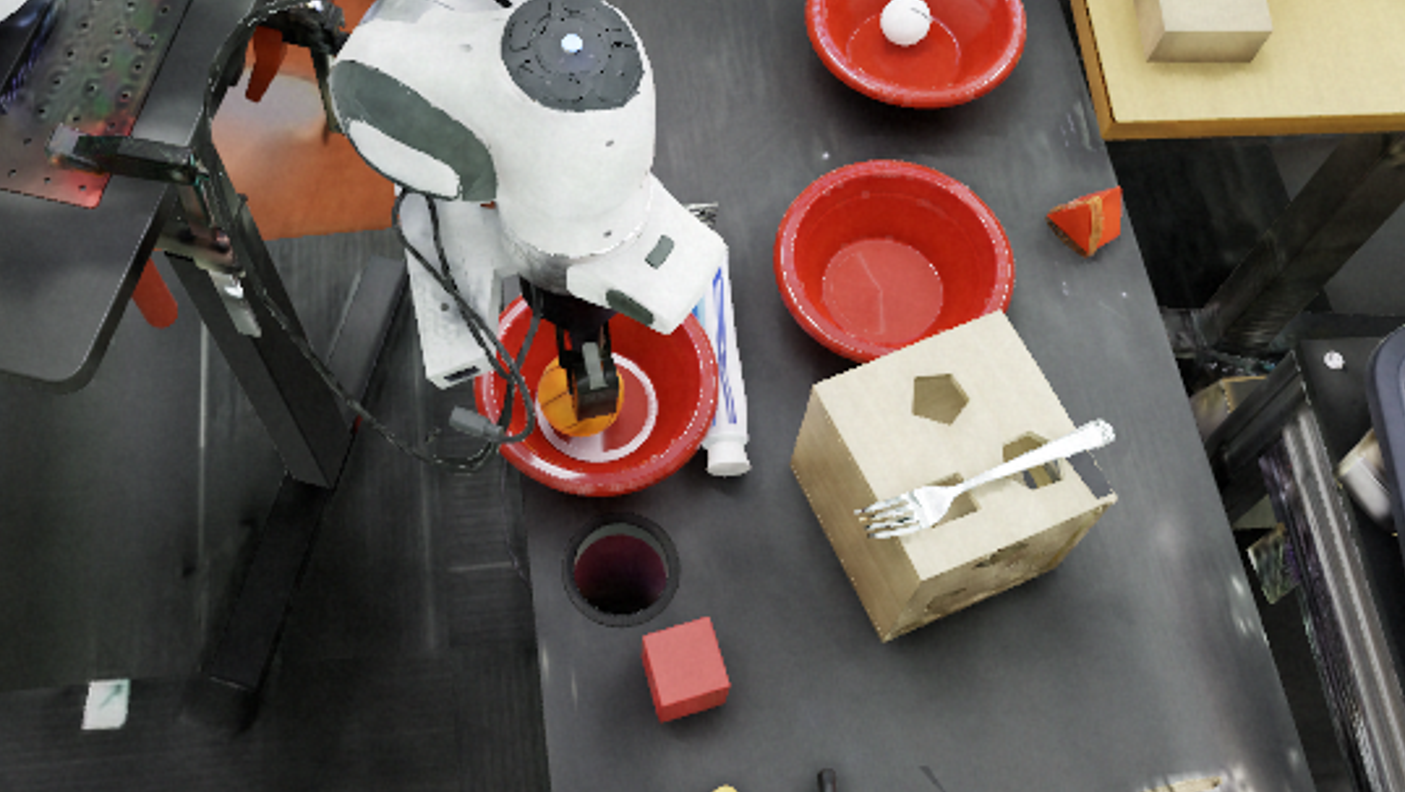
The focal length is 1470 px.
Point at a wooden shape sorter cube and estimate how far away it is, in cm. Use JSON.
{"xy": [972, 375], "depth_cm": 94.9}
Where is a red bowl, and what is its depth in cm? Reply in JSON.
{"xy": [923, 231], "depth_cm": 114.3}
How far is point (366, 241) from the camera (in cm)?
201.6
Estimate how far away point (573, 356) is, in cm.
95.3
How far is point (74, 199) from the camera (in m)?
0.96
